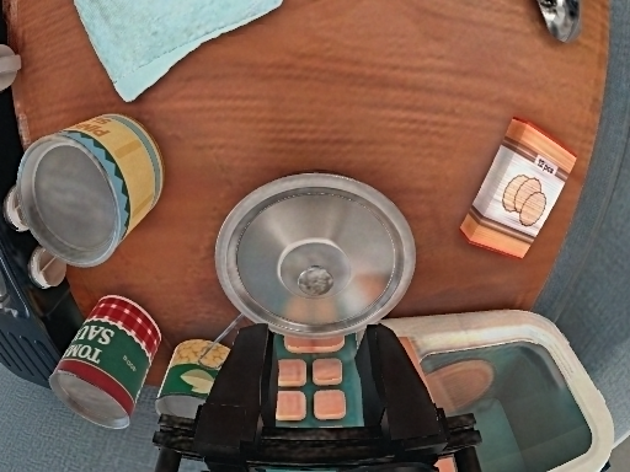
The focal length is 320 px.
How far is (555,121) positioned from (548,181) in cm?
3.9

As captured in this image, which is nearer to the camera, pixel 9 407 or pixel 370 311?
pixel 370 311

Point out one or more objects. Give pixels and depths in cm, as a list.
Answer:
- silver pot lid (320, 261): 15.0 cm
- tomato sauce can (127, 352): 17.7 cm

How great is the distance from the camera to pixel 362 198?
0.443 ft

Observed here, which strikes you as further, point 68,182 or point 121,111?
point 121,111

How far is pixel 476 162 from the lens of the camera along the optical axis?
15.7cm

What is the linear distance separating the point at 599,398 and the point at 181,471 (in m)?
0.32

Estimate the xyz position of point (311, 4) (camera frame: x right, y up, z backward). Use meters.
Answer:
(-0.001, 0.107, -0.119)

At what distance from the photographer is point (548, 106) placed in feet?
0.45

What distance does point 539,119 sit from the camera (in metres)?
0.14

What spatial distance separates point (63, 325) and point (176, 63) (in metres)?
0.22

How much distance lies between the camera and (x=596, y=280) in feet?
0.68

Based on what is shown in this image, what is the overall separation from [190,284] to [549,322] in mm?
266

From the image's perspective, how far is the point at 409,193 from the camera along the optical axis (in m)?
0.17

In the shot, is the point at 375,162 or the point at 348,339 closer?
the point at 375,162

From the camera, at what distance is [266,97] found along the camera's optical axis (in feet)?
0.47

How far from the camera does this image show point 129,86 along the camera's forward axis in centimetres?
12.8

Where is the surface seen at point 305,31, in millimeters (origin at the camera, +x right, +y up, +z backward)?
(-4, 95, -125)
